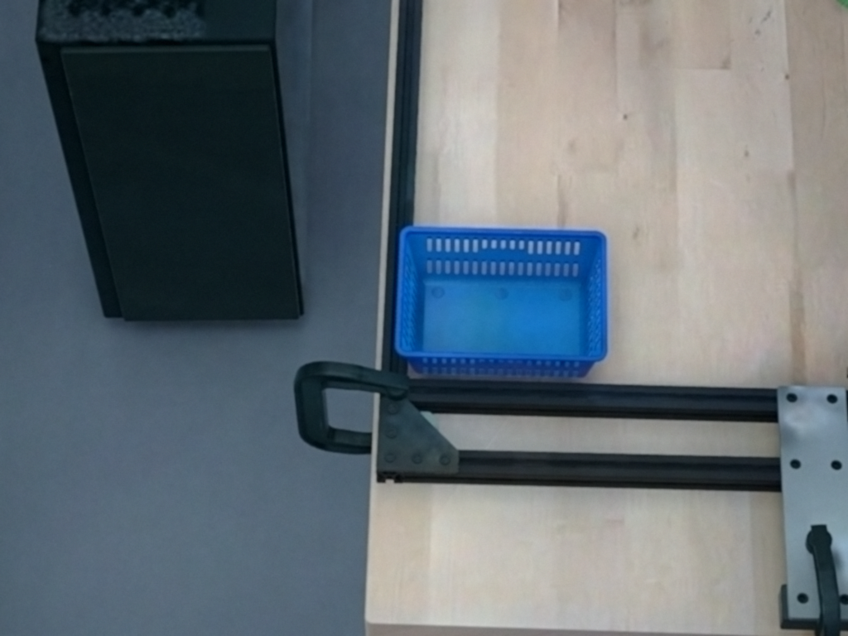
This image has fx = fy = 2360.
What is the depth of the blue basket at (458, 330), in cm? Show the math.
Physical size ≈ 15.6 cm
Opposite edges: (397, 299), (607, 304)
Apparent size = √((607 − 397)² + (304 − 299)²) = 210 px
Depth = focal length × physical size ÷ apparent size = 2360 × 15.6 ÷ 210 = 175.3 cm
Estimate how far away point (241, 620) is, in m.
2.596
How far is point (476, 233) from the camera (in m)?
1.786
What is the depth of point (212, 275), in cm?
266.6
